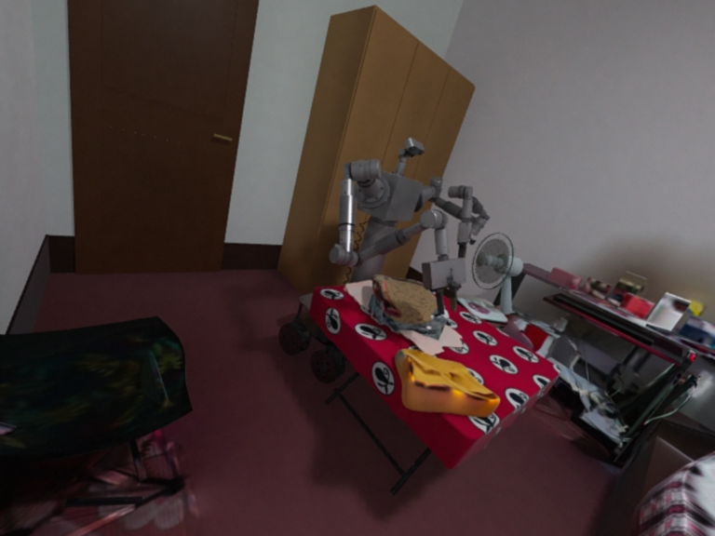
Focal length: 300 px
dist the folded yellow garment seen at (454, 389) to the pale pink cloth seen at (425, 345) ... 0.27 m.
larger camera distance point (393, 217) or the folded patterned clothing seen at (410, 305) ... Point (393, 217).
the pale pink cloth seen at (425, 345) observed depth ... 1.13 m.
